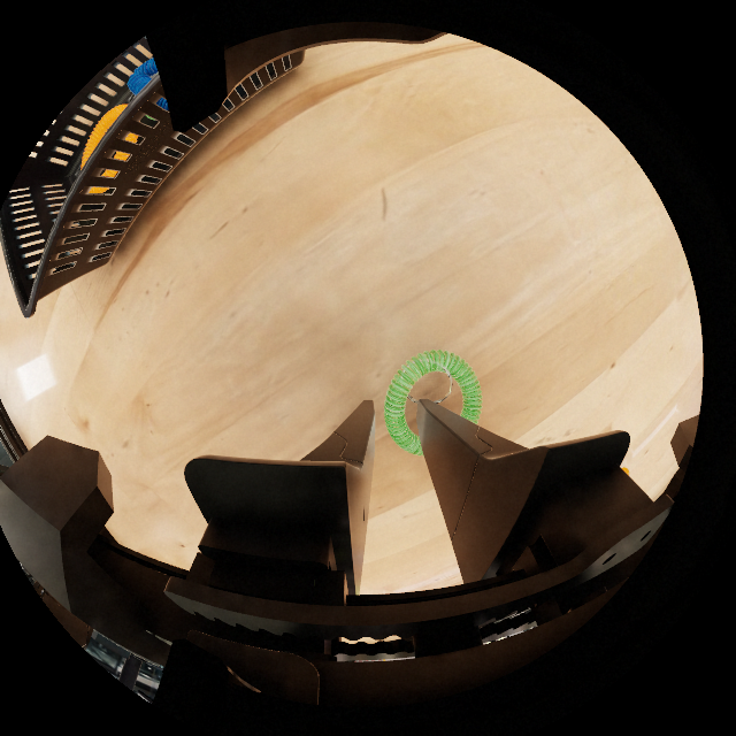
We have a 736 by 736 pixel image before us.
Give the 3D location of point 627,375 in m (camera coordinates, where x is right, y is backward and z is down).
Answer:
(0.167, -0.122, 0.005)

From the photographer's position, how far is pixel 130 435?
0.126 m

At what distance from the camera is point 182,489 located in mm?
140

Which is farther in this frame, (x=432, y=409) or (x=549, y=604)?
(x=432, y=409)

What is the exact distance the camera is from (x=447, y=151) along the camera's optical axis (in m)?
0.083

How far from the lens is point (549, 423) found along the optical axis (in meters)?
0.129

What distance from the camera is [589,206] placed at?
0.289 feet

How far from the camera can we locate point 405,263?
3.94 inches

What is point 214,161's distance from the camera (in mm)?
80

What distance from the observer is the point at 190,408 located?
11.9 cm

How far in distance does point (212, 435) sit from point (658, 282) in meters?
0.284

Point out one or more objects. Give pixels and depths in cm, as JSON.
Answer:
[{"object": "black basket", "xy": [116, 207], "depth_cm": 6.1}]

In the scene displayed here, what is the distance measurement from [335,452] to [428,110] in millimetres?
130

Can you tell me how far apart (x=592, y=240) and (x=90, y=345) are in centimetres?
28.2

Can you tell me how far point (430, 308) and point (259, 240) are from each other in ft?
0.241

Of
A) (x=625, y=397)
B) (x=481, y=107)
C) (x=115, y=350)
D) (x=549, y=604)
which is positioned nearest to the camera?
(x=549, y=604)

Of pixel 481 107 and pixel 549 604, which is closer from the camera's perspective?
pixel 549 604

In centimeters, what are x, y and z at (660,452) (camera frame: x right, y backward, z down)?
(29.8, -15.6, 8.6)
